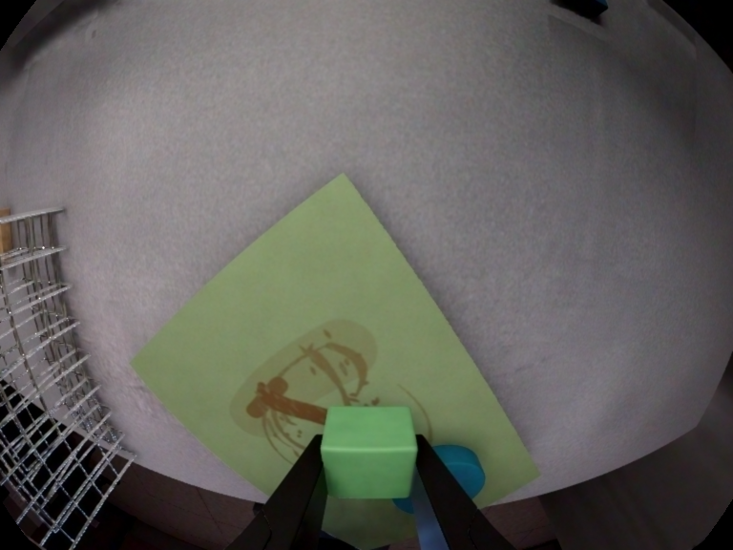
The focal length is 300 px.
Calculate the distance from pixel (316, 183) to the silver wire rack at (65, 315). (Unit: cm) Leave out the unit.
23.6
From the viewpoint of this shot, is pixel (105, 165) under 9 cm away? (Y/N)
N
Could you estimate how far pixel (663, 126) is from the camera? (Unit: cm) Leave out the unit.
11.1
